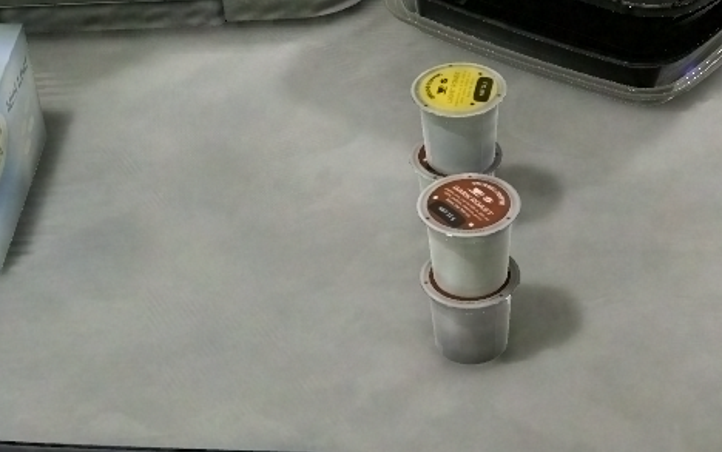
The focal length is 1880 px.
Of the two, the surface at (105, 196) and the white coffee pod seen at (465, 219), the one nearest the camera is the white coffee pod seen at (465, 219).
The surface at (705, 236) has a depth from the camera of 1.03 m.
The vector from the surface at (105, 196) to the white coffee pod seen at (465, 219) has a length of 0.27 m.
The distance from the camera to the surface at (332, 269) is 1.03 m.
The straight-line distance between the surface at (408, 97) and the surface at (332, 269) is 0.17 m.
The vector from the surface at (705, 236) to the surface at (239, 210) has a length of 0.26 m.
